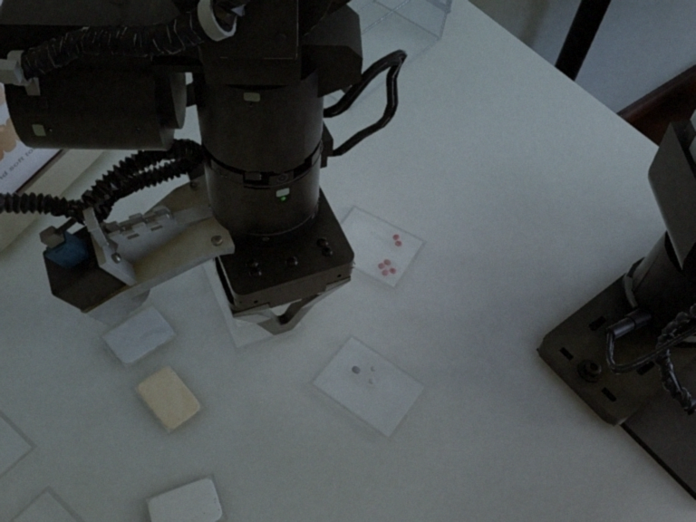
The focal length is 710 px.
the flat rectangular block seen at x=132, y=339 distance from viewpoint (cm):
44.0
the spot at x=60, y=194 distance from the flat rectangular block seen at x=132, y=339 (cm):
13.1
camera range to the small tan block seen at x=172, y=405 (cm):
41.7
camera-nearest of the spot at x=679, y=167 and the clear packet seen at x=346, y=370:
spot at x=679, y=167
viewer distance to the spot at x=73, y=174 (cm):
50.3
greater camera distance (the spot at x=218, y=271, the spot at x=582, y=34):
spot at x=582, y=34
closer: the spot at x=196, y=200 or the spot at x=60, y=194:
spot at x=196, y=200
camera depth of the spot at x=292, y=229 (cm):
35.5
